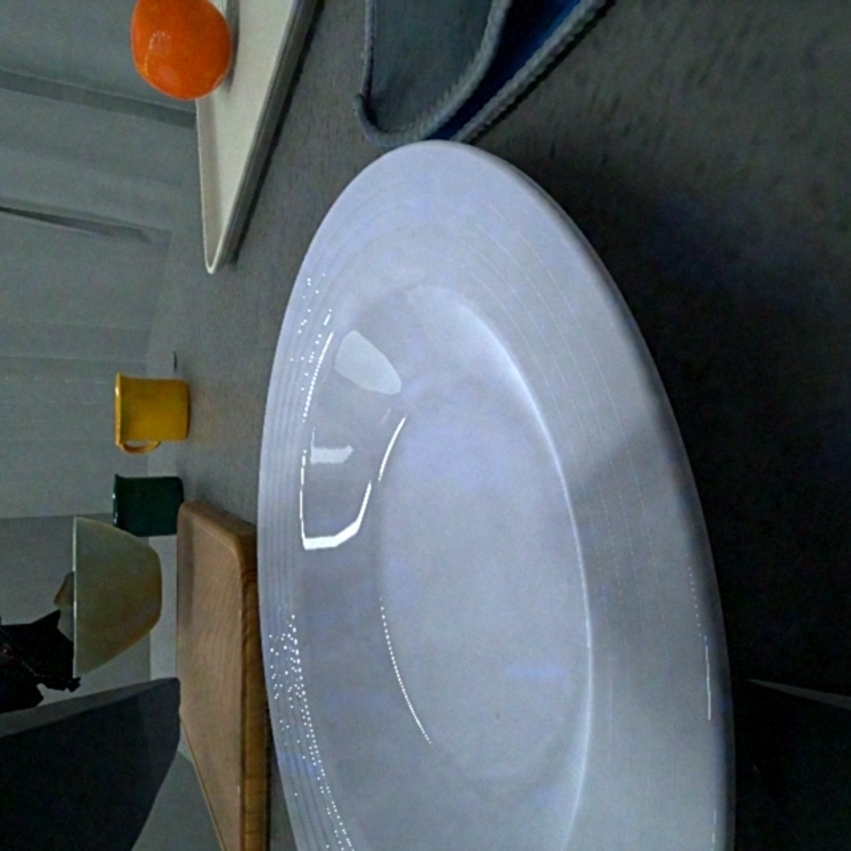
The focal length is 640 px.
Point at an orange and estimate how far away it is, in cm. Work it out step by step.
Position in the image: (169, 47)
Edges: (131, 49), (231, 49)
Apparent span = 231 - 131 = 100 px
True span ≈ 7.2 cm
Distance = focal length * true span / apparent span = 640 * 7.2 / 100 = 46.1 cm
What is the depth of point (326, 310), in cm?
21.2
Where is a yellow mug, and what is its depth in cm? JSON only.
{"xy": [146, 398], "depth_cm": 67.3}
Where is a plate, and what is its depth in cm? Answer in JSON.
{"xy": [552, 698], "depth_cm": 14.7}
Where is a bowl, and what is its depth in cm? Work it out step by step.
Position in the image: (119, 583)
Edges: (117, 528), (117, 656)
Apparent span = 656 - 528 = 128 px
True span ≈ 10.6 cm
Distance = focal length * true span / apparent span = 640 * 10.6 / 128 = 53.0 cm
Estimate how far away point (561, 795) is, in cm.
13.3
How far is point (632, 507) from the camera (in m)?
0.089
